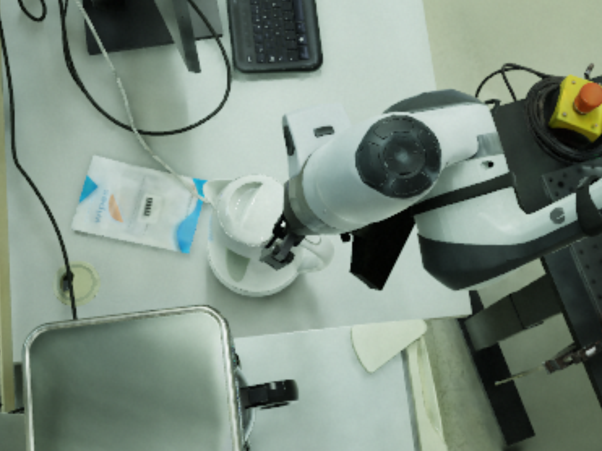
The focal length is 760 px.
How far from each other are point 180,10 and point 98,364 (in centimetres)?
48.4

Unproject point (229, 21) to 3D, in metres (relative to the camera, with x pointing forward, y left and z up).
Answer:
(1.371, 0.125, 0.358)

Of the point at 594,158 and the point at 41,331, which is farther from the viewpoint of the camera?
the point at 594,158

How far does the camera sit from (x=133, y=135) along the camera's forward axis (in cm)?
133.2

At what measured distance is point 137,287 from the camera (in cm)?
125.9

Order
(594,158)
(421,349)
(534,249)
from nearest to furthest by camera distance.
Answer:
(534,249)
(421,349)
(594,158)

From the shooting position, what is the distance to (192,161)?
1.324 meters

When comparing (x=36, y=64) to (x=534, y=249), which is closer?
(x=534, y=249)

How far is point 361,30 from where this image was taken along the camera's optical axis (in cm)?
141.1

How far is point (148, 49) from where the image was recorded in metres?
1.378

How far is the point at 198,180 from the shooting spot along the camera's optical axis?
1.309 meters

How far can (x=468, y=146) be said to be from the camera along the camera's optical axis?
660 millimetres

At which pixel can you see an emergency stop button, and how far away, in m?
[584, 98], 1.157 m

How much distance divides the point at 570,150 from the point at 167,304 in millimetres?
701

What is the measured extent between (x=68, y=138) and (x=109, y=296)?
28.4 cm

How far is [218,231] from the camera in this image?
1.081 metres

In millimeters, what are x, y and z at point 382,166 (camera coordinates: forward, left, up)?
(611, -65, 47)

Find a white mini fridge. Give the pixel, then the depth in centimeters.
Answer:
(432,440), 108.6 centimeters

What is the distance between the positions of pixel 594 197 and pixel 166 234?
81.0 cm
